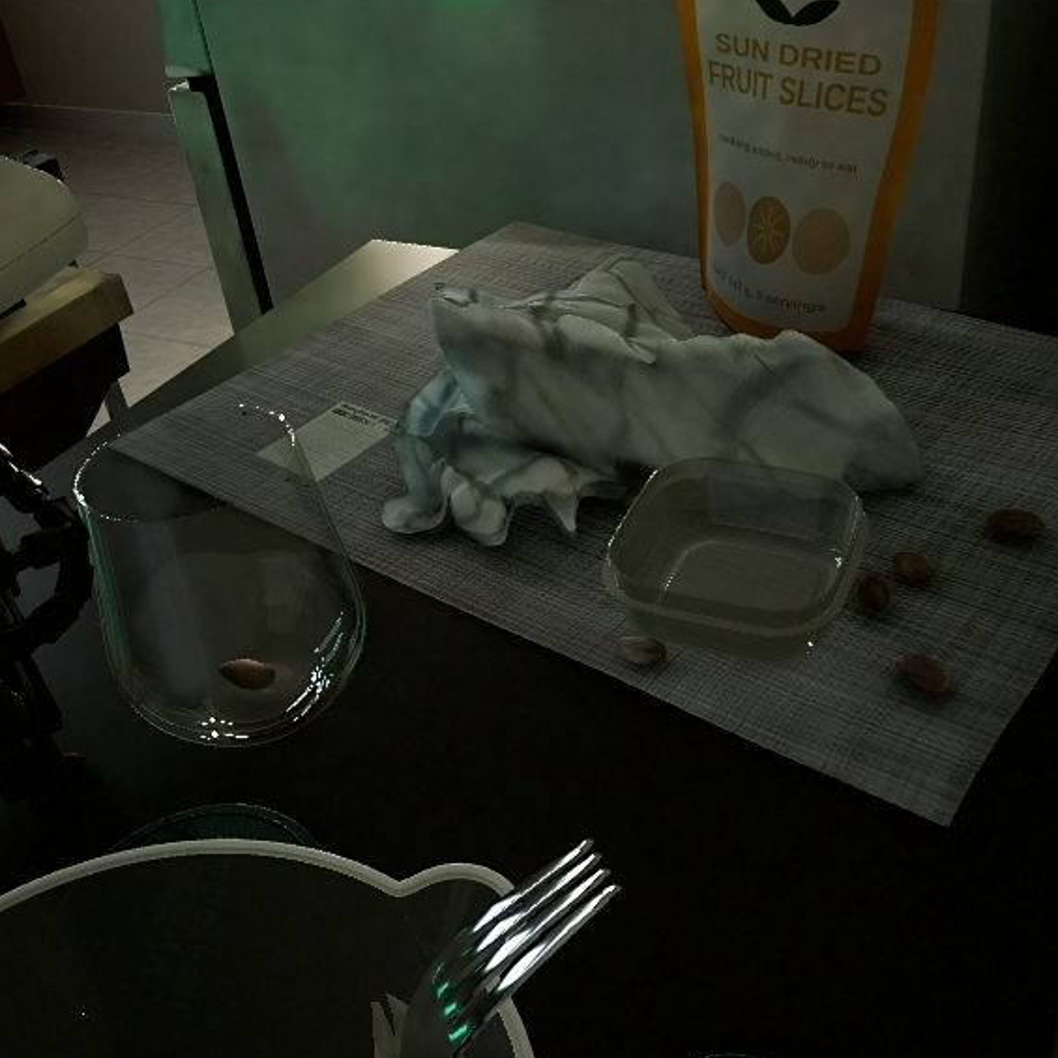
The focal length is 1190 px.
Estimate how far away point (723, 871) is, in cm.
36.6
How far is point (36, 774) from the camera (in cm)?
40.2
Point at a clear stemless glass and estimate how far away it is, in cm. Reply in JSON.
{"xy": [193, 502], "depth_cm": 43.8}
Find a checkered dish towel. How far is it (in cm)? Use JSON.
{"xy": [605, 427], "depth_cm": 50.9}
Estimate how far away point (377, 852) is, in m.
0.384
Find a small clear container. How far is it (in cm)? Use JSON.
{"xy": [699, 540], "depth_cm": 49.9}
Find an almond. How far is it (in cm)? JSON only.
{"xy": [916, 675], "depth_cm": 41.5}
